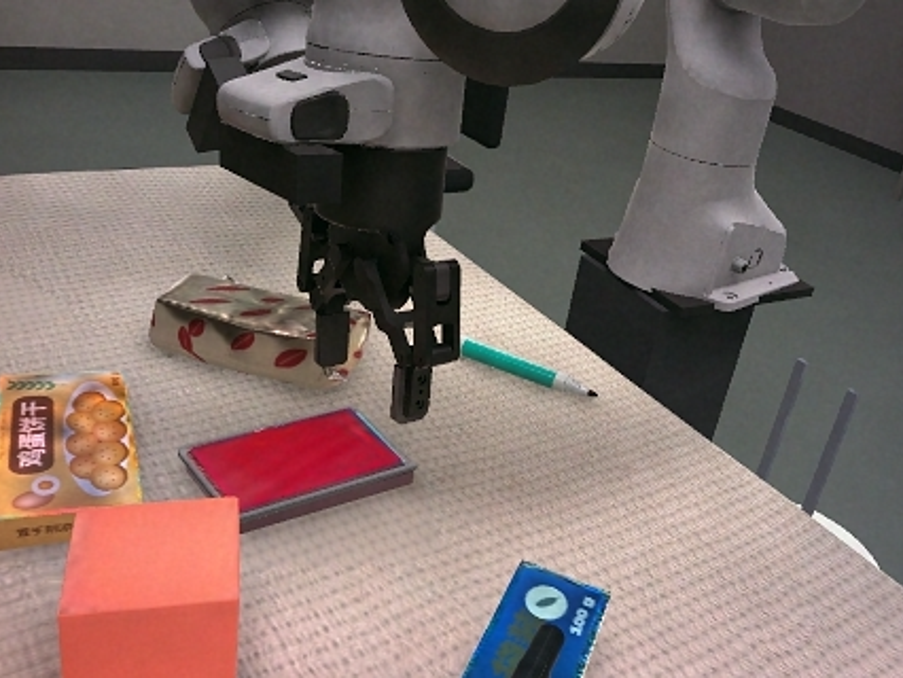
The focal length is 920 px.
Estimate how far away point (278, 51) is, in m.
0.716
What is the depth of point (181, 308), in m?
0.680
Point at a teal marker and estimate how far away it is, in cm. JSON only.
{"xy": [541, 378], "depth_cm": 73.9}
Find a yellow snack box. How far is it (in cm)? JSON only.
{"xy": [90, 454], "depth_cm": 54.2}
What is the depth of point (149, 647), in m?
0.404
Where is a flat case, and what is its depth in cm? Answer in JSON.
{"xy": [352, 448], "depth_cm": 60.6}
